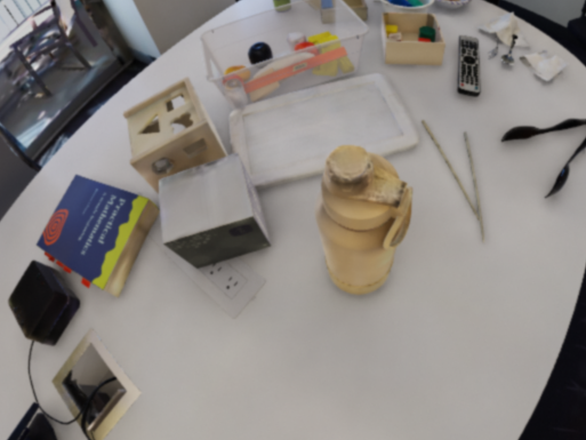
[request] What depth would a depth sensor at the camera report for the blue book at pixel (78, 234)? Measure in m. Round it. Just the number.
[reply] 0.55
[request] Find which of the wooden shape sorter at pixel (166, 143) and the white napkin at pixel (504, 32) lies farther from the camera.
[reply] white napkin
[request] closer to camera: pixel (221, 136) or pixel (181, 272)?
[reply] pixel (181, 272)
